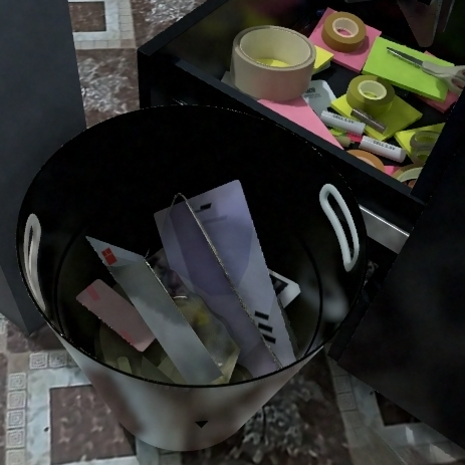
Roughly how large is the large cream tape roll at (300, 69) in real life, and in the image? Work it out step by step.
Actual size: about 8.9 cm
Edges: (231, 58), (313, 68)
Apparent size = sqrt((313 - 231)^2 + (68 - 58)^2) = 83 px
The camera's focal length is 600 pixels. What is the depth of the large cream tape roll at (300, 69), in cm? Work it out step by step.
Distance from the camera = focal length * actual size / apparent size = 600 * 8.9 / 83 = 64.3 cm
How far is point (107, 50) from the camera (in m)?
1.042
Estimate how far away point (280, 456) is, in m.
0.677
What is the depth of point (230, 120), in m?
0.554
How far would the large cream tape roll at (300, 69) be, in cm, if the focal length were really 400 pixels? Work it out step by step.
Distance from the camera = focal length * actual size / apparent size = 400 * 8.9 / 83 = 42.9 cm
